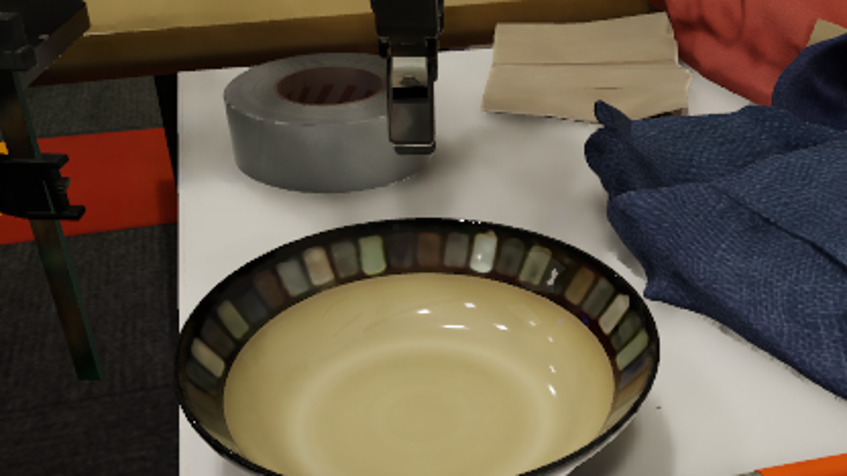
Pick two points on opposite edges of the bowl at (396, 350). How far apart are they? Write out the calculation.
Real size ≈ 19.8 cm
Edges: (171, 373), (657, 373)
Apparent size = 657 - 171 = 486 px
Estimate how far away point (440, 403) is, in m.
0.430
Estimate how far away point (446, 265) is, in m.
0.477
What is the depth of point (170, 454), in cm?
143.7
